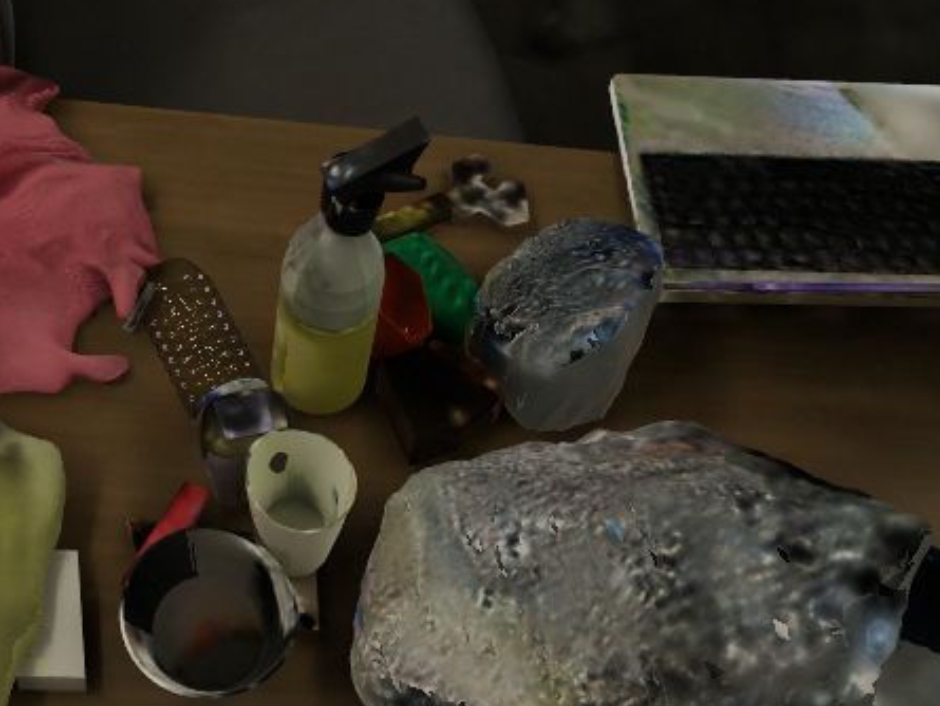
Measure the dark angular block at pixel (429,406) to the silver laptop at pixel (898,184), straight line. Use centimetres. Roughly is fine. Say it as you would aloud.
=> forty-six centimetres
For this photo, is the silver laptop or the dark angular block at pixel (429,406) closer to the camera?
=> the dark angular block
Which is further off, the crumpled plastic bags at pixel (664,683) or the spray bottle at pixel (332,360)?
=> the spray bottle
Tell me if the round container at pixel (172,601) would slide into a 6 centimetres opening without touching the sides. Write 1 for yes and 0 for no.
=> 0
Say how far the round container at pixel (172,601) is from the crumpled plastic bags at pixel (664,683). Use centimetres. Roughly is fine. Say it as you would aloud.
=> thirty centimetres
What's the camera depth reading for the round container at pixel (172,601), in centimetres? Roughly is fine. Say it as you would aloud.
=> one hundred seven centimetres
